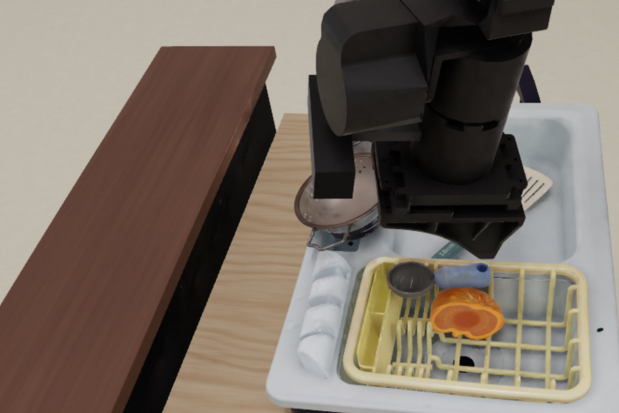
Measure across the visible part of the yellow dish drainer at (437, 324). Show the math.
Actual size ≈ 18.7 cm
Endpoints: (352, 318), (590, 335)
Size in the image = √((590 − 352)² + (335 − 318)²) = 239 px
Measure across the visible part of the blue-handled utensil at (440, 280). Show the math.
Actual size ≈ 8.7 cm
Endpoints: (386, 280), (490, 280)
Size in the image = 490 − 386 = 104 px
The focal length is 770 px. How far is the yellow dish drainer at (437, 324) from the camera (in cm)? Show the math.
Depth = focal length × actual size ÷ size in the image = 770 × 18.7 ÷ 239 = 60.2 cm
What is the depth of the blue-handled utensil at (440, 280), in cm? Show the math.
Depth = focal length × actual size ÷ size in the image = 770 × 8.7 ÷ 104 = 64.4 cm
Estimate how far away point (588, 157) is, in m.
0.75
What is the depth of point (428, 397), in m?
0.58
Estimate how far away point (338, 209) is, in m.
0.74
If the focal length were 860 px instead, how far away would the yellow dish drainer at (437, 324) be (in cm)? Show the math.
Depth = focal length × actual size ÷ size in the image = 860 × 18.7 ÷ 239 = 67.3 cm
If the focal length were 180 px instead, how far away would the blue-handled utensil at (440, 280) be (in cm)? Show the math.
Depth = focal length × actual size ÷ size in the image = 180 × 8.7 ÷ 104 = 15.1 cm
